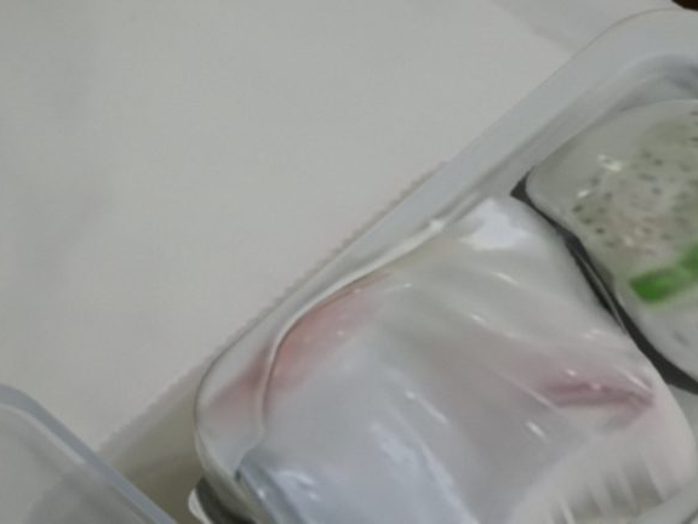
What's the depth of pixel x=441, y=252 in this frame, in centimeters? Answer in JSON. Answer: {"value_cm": 100.2}
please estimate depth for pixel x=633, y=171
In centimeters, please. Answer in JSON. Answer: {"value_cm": 100.9}
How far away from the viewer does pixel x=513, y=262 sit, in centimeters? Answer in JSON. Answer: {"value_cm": 99.7}
